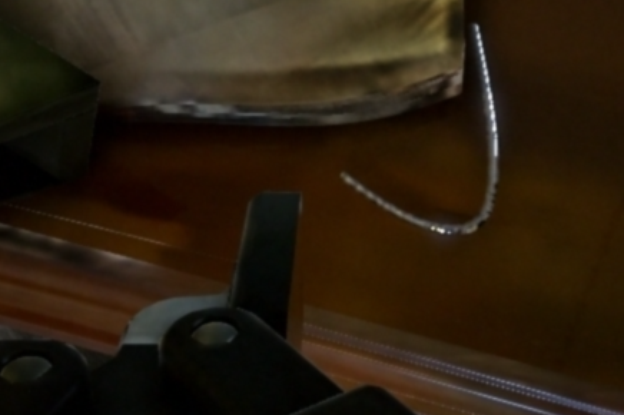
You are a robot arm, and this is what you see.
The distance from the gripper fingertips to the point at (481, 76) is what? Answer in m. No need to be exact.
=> The Euclidean distance from the gripper fingertips to the point at (481, 76) is 0.09 m.
